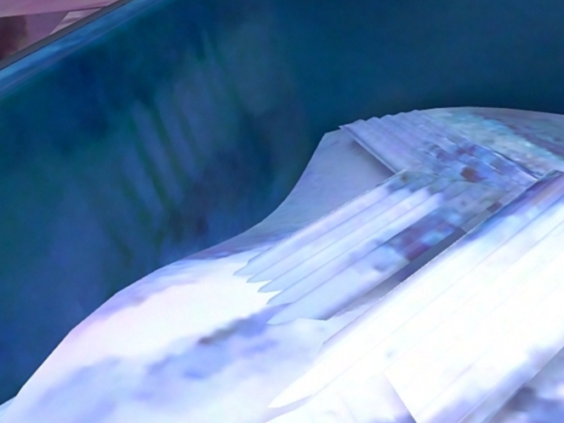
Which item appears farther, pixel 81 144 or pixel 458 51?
pixel 458 51

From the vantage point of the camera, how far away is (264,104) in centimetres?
41.3

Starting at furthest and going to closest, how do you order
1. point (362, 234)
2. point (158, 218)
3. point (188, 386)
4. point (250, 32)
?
1. point (250, 32)
2. point (158, 218)
3. point (362, 234)
4. point (188, 386)

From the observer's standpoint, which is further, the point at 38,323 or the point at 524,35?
the point at 524,35

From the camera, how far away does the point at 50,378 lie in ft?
0.633

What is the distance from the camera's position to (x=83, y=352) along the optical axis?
7.83 inches

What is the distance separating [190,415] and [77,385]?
1.37 inches

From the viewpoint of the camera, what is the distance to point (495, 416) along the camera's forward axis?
0.165 metres

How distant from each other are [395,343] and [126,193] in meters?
0.156

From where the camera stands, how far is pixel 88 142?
0.281m

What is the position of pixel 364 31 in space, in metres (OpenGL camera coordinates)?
(0.045, 0.098, -0.383)

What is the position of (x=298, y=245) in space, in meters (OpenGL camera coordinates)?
(0.006, -0.012, -0.244)

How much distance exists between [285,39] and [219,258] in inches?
7.41

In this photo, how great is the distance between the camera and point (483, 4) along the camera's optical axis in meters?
0.354

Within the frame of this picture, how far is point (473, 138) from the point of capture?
339mm

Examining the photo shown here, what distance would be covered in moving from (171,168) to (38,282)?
0.098 meters

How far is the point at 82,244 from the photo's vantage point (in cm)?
27.2
